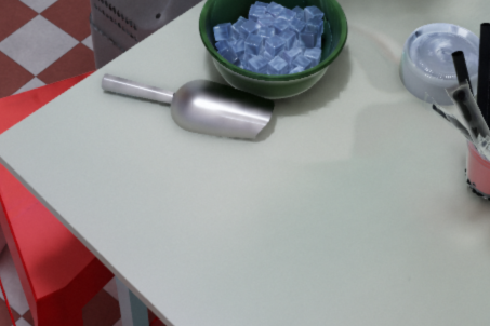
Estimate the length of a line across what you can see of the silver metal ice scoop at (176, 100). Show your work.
Physical size ≈ 20.6 cm
Opposite edges: (101, 86), (269, 119)
Size in the image = √((269 - 101)² + (119 - 86)²) = 171 px
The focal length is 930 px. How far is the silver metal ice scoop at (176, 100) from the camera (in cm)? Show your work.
Distance = focal length · physical size / size in the image = 930 · 20.6 / 171 = 112.0 cm
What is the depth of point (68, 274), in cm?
127.2
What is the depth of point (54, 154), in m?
1.055
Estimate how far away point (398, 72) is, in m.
1.128
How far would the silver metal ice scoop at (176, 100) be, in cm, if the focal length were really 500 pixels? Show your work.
Distance = focal length · physical size / size in the image = 500 · 20.6 / 171 = 60.2 cm
